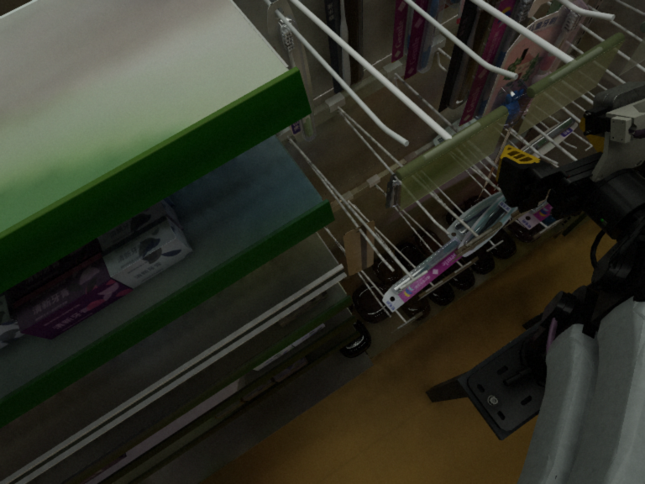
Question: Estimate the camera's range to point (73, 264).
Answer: 0.429 meters.

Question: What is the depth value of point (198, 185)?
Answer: 0.503 meters.

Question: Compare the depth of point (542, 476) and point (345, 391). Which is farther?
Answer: Point (345, 391).

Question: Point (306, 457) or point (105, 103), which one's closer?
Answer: Point (105, 103).

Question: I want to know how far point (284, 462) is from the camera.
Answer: 1.427 meters.

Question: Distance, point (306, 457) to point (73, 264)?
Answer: 1.270 meters.

